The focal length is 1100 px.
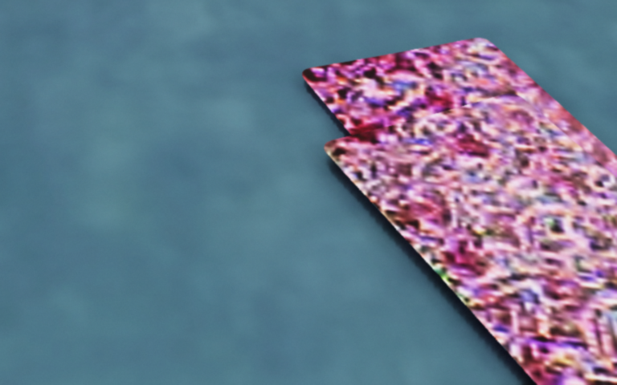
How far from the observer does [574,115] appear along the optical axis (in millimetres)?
271

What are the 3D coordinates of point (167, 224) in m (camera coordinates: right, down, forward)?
(-0.029, 0.007, 0.225)

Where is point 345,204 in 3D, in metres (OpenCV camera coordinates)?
(0.008, 0.003, 0.235)

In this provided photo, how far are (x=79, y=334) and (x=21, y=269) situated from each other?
0.021 meters

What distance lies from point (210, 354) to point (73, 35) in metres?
0.112

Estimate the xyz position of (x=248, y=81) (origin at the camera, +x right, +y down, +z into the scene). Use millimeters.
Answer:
(-15, -27, 269)

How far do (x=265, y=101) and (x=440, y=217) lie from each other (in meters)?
0.057

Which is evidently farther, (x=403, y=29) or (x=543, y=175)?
(x=403, y=29)

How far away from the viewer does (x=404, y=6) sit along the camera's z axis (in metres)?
0.306

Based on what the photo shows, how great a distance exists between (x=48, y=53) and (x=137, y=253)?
7.6 cm

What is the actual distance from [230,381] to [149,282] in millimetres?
29

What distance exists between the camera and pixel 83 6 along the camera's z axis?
0.945ft

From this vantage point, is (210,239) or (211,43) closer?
(210,239)

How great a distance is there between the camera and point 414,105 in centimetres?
26.3

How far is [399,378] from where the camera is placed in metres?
0.198

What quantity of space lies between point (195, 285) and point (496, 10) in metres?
0.141

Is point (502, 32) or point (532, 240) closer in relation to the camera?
point (532, 240)

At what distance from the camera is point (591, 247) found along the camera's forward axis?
228mm

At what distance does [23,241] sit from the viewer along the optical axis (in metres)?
0.217

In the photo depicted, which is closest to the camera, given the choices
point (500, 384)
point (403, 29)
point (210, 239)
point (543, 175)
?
point (500, 384)

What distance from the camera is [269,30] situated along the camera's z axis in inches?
11.35

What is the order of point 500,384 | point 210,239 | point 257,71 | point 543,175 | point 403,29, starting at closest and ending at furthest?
point 500,384, point 210,239, point 543,175, point 257,71, point 403,29

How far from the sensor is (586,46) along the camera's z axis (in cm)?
29.8
